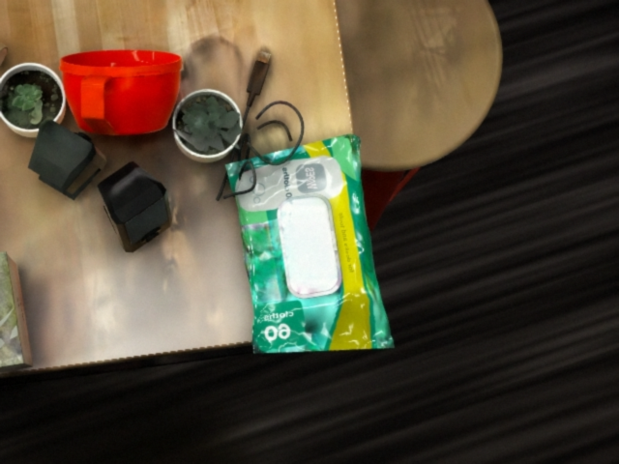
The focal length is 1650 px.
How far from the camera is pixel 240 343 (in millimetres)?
1926

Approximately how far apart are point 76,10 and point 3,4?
8.6 centimetres

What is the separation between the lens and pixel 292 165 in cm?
193.3

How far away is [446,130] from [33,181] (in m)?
0.648

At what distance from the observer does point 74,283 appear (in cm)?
191.4

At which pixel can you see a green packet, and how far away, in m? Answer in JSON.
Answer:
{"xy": [326, 252], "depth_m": 1.903}

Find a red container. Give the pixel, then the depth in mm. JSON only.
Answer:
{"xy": [130, 76], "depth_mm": 1811}

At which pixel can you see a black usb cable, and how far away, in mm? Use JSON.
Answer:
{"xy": [254, 77], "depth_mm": 1953}

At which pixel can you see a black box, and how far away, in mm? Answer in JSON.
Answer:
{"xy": [63, 167], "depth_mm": 1770}

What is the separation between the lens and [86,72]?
5.959ft

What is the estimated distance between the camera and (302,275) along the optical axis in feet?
6.233

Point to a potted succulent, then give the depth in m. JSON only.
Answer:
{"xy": [203, 128], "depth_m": 1.892}

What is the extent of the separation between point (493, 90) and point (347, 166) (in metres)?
0.456

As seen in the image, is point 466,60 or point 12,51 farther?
point 466,60

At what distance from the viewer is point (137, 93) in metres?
1.821

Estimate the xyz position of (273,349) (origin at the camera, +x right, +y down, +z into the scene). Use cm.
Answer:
(-4.2, 13.5, 189.5)

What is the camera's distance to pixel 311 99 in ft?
6.453

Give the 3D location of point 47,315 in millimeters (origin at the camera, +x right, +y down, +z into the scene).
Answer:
(-302, 97, 1907)

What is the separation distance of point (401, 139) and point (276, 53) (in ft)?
1.255

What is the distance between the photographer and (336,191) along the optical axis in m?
1.925

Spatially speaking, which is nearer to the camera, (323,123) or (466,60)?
(323,123)
